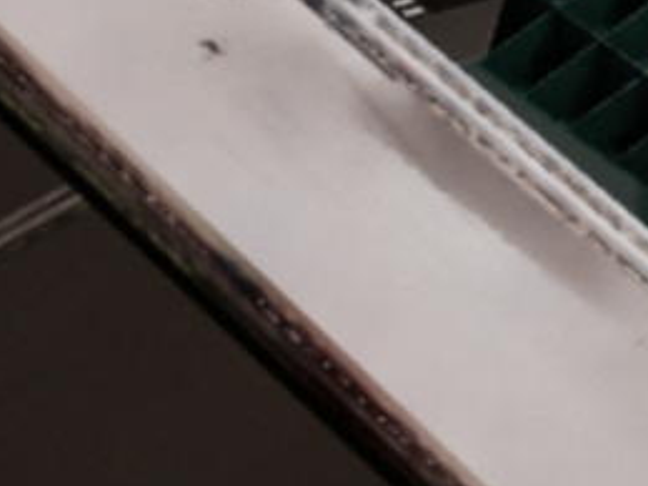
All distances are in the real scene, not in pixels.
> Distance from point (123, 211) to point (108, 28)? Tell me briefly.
~0.6 ft
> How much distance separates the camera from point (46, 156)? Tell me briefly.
The depth is 14.4 ft.
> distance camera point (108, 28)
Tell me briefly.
The camera is 14.4 ft from point (108, 28).
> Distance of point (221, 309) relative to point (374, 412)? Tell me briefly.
That's roughly 0.7 ft.
